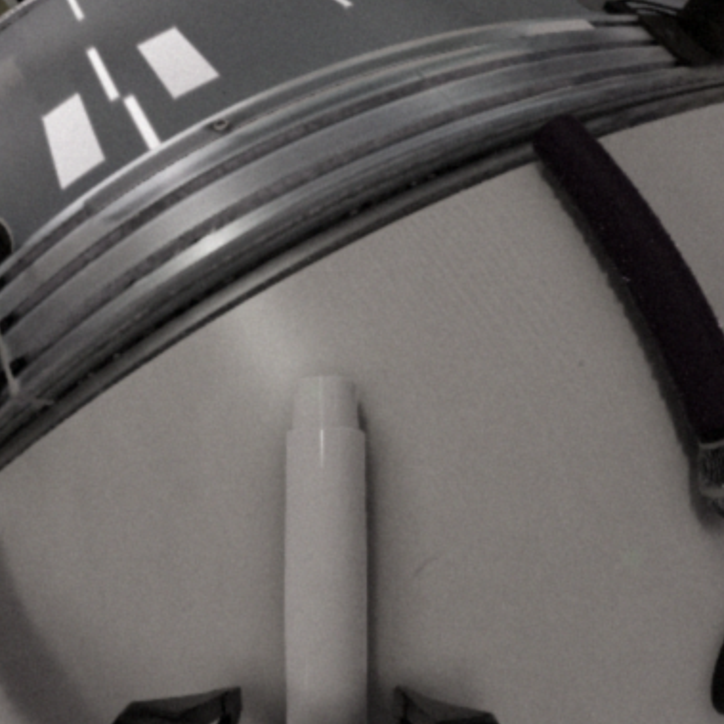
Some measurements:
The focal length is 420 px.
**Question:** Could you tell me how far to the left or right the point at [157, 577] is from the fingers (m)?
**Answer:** Left 0.076 m.

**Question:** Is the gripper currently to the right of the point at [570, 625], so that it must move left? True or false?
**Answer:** False.

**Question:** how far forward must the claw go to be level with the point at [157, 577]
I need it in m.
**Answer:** 0.013 m.

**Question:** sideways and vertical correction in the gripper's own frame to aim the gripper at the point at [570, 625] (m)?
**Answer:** Right 0.127 m, up 0.025 m.

